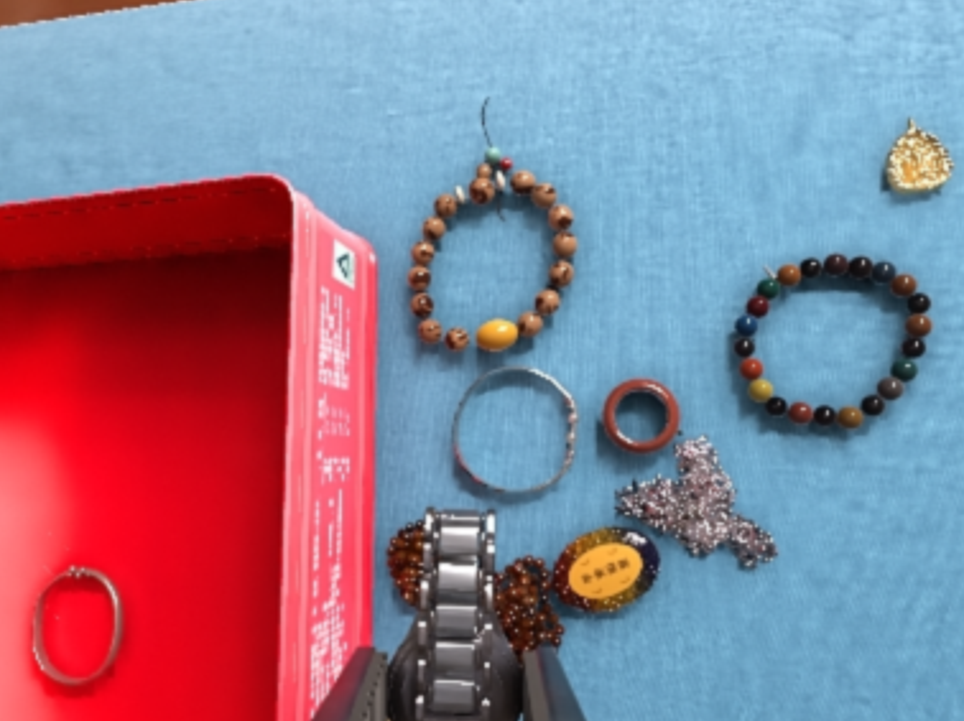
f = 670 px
Looking down the gripper's axis, the fingertips are behind the gold pendant near x=906, y=171 by 0.092 meters.
In the wrist view, the vertical jog that puts the tool tip in line with the tangled necklace near x=671, y=503 is 0.025 meters up.
Horizontally, the gold pendant near x=906, y=171 is offset from the gripper to the right.
The side offset from the fingertips to the red brown ring near x=610, y=421 works out to 0.055 meters right.
